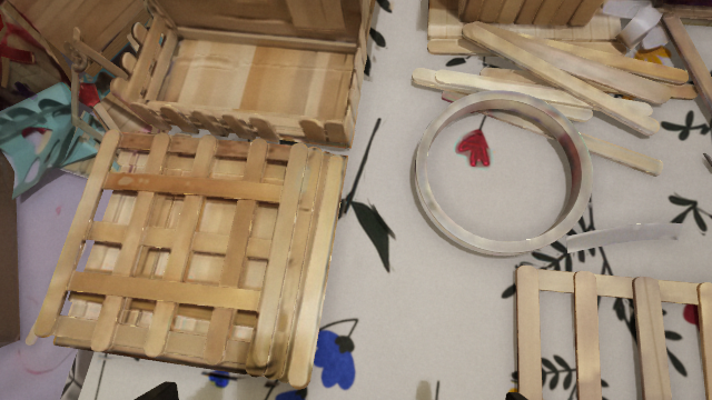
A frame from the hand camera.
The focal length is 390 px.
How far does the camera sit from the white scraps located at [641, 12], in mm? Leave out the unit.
202
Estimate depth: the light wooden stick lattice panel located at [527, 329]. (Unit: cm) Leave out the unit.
16.8
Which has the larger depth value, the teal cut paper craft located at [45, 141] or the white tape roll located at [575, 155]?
teal cut paper craft
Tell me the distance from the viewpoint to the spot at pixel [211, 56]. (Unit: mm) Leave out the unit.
221
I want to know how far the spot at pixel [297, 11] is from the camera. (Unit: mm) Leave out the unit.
186
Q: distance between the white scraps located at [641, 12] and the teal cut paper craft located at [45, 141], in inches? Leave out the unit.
20.3
